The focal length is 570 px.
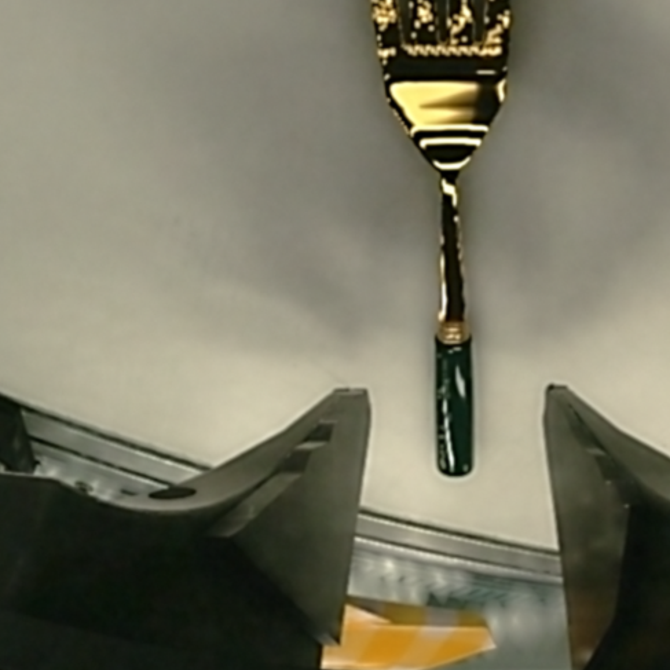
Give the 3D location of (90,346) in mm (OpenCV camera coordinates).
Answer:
(-85, 3, 185)

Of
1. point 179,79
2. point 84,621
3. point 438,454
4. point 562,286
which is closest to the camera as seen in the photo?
point 84,621

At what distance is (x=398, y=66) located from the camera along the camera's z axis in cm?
9.9

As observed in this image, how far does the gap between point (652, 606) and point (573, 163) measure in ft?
0.294

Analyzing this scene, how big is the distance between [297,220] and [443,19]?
59mm

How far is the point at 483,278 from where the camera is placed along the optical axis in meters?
0.140

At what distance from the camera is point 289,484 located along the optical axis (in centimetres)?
8.7

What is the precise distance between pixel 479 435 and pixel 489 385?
1.14 inches

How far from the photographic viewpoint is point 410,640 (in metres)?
0.361

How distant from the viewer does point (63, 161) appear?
13.0cm

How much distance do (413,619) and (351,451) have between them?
0.937 ft

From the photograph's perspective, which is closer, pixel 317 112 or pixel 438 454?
pixel 317 112

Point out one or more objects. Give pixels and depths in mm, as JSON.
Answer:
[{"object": "fork", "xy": [443, 113], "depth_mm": 107}]

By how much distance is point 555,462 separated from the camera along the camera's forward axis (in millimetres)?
127

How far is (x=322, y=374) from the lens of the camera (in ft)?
0.587

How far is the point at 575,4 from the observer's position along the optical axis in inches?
3.38

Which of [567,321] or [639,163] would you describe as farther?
[567,321]

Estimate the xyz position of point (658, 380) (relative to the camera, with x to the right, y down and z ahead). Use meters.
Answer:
(0.101, 0.013, 0.157)
